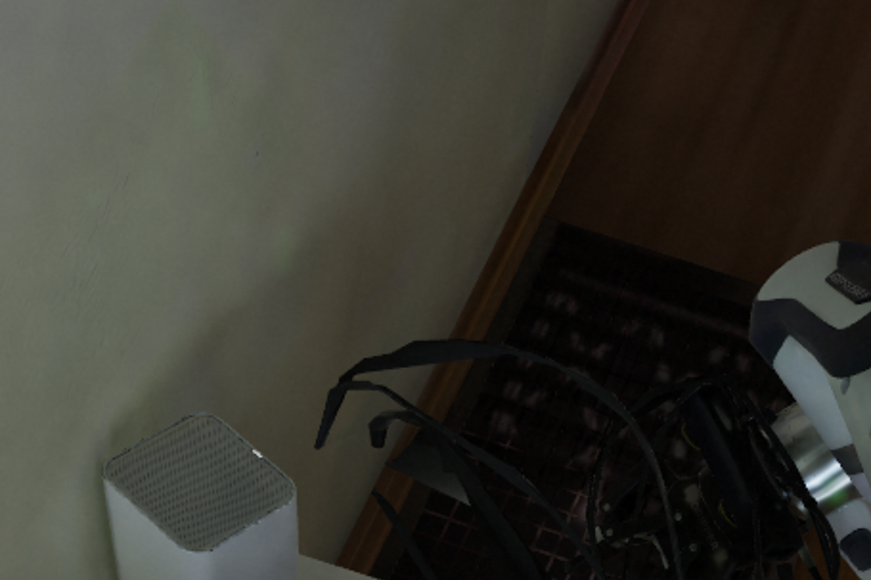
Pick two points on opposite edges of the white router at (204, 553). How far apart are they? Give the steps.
Real size ≈ 13.4 cm
Edges: (117, 567), (298, 539)
Size in the image = sqrt((298 - 117)^2 + (567 - 539)^2) = 183 px
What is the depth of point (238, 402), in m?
1.65
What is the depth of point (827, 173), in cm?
269.2
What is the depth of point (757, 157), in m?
2.70
